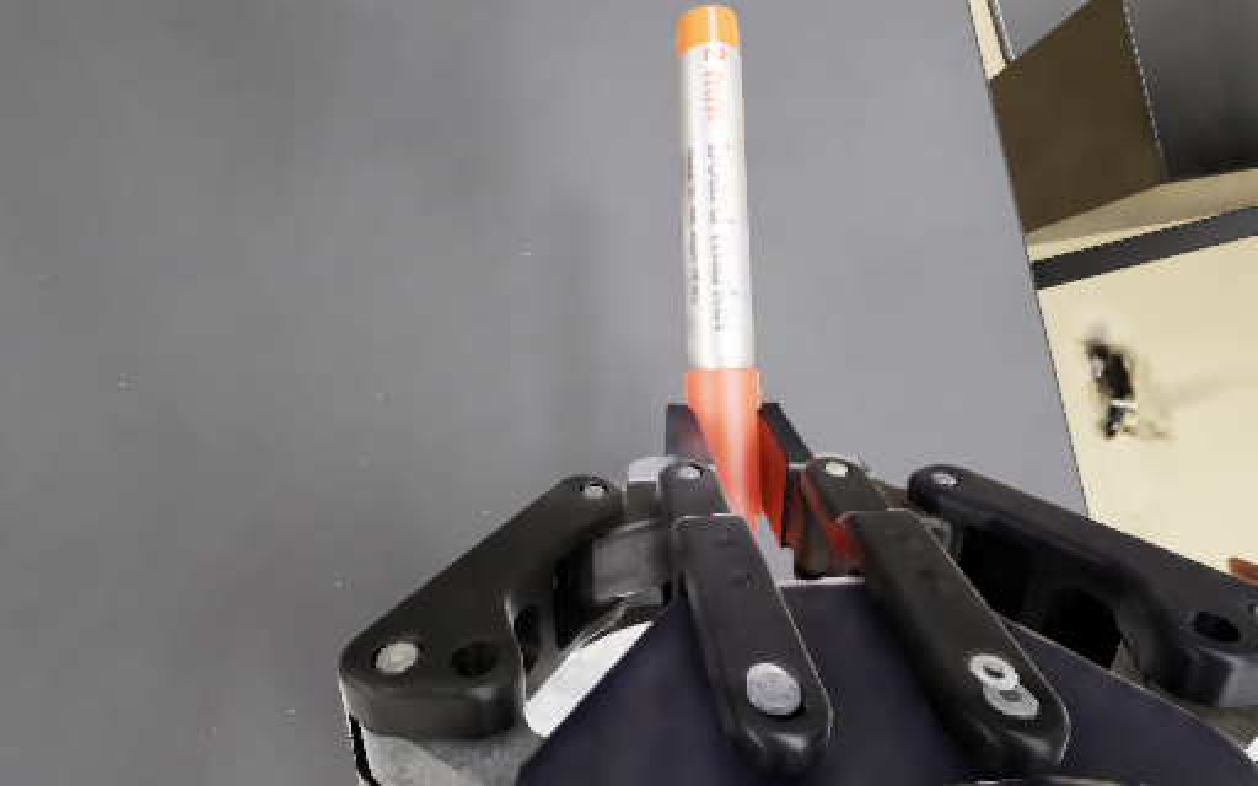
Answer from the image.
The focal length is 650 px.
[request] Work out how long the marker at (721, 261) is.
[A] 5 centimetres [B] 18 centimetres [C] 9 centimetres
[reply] C
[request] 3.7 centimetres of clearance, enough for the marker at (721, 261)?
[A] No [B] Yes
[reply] B
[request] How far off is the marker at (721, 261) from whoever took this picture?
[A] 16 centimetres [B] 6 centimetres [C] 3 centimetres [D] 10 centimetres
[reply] A
